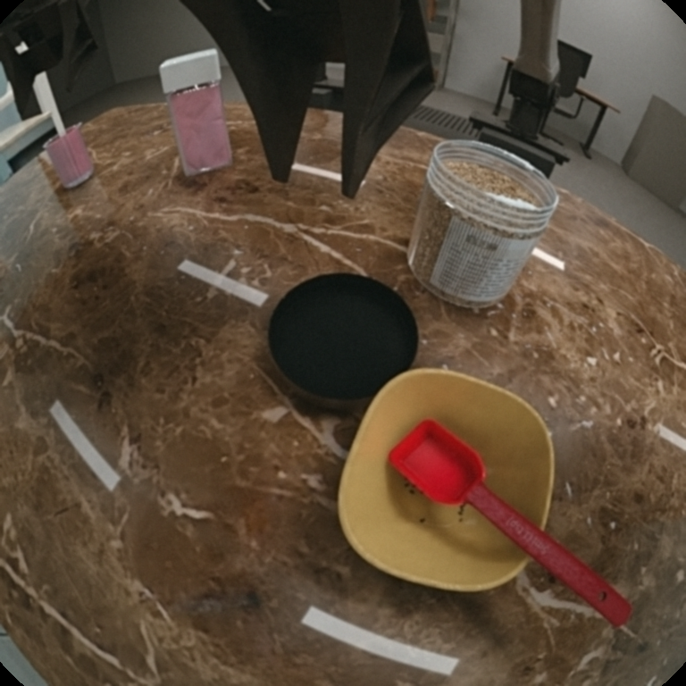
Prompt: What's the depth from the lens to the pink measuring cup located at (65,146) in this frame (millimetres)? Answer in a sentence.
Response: Measured from the camera, the pink measuring cup located at (65,146) is 263 millimeters away.

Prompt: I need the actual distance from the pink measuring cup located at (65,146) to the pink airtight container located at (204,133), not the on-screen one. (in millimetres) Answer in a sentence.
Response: Measured point to point, the pink measuring cup located at (65,146) and the pink airtight container located at (204,133) are 236 millimeters apart.

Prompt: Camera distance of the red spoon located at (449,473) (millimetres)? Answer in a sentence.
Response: The camera sees the red spoon located at (449,473) at a depth of 139 millimeters.

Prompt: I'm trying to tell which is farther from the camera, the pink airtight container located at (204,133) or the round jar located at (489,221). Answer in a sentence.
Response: Of the pink airtight container located at (204,133) and the round jar located at (489,221), the more remote from the camera is the pink airtight container.

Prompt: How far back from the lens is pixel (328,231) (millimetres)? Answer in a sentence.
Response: The camera is separated from pixel (328,231) by 250 millimeters.

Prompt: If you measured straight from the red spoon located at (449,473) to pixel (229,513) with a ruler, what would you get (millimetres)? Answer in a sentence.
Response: Pixel (229,513) lies at a distance from the red spoon located at (449,473) of about 110 millimeters.

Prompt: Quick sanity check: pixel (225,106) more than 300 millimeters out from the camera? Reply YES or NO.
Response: YES

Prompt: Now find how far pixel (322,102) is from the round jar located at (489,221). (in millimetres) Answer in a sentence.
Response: A string stretched from the round jar located at (489,221) to pixel (322,102) would measure 552 millimeters.

